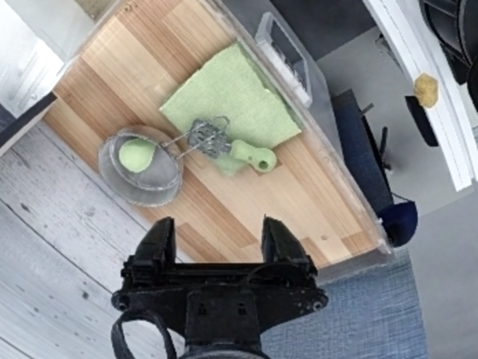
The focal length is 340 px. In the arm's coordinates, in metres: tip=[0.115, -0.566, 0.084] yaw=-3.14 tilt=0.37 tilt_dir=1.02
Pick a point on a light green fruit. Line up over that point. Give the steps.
Light green fruit: at (136, 159)
Spot straight below the gripper: (246, 119)
Gap right in the picture ≈ -0.107 m
Gap up in the picture ≈ -0.042 m
Picture right, in the arm's axes = (cos(yaw), sin(yaw)) = (cos(-3.14), sin(-3.14)) = (-1.000, -0.002)
Picture up, in the arm's axes = (-sin(yaw), cos(yaw)) = (0.002, -1.000)
Move = gap right * picture right + gap up * picture up = -0.107 * (-1.000, -0.002) + (-0.042) * (0.002, -1.000) = (0.107, 0.042) m
Target = tip + move = (0.115, -0.566) + (0.107, 0.042) = (0.222, -0.524) m
Length of the move = sqrt(0.107^2 + 0.042^2) = 0.115 m
Lined up before moving (within 0.02 m)? 0.115 >= 0.02, so no
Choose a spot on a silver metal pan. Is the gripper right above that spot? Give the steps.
Silver metal pan: at (148, 187)
Spot straight below the gripper: (246, 119)
Gap right in the picture ≈ -0.113 m
Gap up in the picture ≈ -0.106 m
Picture right, in the arm's axes = (cos(yaw), sin(yaw)) = (cos(-3.14), sin(-3.14)) = (-1.000, -0.002)
Picture up, in the arm's axes = (-sin(yaw), cos(yaw)) = (0.002, -1.000)
Move = gap right * picture right + gap up * picture up = -0.113 * (-1.000, -0.002) + (-0.106) * (0.002, -1.000) = (0.113, 0.106) m
Target = tip + move = (0.115, -0.566) + (0.113, 0.106) = (0.228, -0.460) m
Length of the move = sqrt(0.113^2 + 0.106^2) = 0.155 m
Lined up (within 0.02 m)? 0.155 >= 0.02, so no
